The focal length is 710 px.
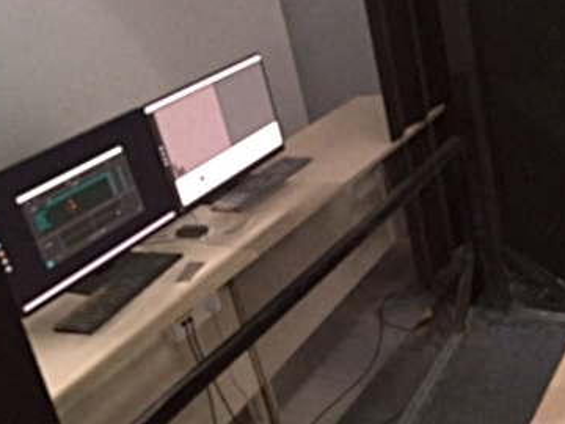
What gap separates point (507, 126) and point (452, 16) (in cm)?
56.8

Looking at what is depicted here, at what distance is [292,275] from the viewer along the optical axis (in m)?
2.296

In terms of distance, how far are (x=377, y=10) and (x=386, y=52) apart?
0.146 m

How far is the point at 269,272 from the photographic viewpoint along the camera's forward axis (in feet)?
7.226

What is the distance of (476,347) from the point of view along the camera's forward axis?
2458 millimetres

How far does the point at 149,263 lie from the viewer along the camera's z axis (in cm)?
196.8

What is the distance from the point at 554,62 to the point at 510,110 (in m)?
0.241

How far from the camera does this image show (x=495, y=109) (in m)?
2.583

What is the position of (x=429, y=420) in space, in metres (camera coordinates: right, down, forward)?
(0.460, 0.652, 2.175)

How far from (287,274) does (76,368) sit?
85.6 cm

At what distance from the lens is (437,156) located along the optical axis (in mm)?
2247

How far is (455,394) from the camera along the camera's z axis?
7.390ft

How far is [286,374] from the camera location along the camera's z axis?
8.537 ft

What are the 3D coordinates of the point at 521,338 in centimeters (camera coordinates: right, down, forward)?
(84.6, 44.7, 244.1)

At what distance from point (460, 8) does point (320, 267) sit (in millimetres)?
1019

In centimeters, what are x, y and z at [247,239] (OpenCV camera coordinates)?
(-9.8, 7.8, 201.4)

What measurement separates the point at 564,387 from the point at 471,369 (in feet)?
3.674

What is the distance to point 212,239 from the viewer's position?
207.4 centimetres
